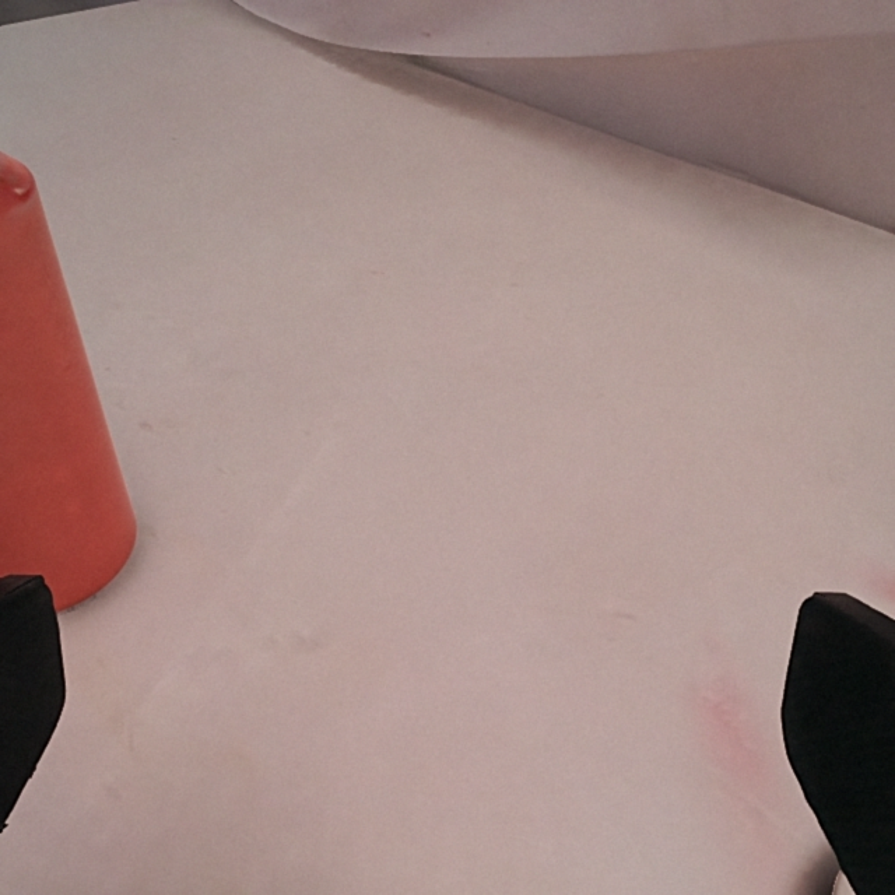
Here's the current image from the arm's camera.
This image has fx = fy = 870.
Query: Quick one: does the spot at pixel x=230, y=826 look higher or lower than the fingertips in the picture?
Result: In the picture, the spot at pixel x=230, y=826 appears lower than the fingertips.
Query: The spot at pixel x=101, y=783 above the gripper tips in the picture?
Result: No.
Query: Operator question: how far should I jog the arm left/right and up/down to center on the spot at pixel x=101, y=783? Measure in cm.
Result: The offset is 10.4 centimeters left and 12.3 centimeters down.
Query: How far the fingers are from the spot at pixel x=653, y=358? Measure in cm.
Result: My estimate: 35.6 centimeters.
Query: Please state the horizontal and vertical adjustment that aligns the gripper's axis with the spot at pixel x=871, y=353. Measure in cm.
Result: In gripper coordinates, pointing the fingers straight at the spot at pixel x=871, y=353 calls for a shift of 22.8 centimeters right and 4.5 centimeters down.
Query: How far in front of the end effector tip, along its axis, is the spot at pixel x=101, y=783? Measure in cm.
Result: 11.3 centimeters.
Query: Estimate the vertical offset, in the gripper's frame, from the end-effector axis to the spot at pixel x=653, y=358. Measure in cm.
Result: In the end effector's frame, the vertical correction needed to align with the spot at pixel x=653, y=358 is 4.6 centimeters down.
